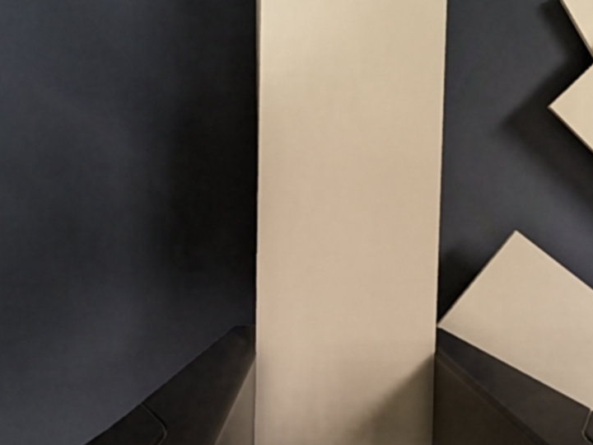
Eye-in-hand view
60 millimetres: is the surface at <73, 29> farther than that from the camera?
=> yes
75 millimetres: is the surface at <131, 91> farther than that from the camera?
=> yes
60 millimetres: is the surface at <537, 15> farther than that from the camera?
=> yes
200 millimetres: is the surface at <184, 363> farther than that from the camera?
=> no
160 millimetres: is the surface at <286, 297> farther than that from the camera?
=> no
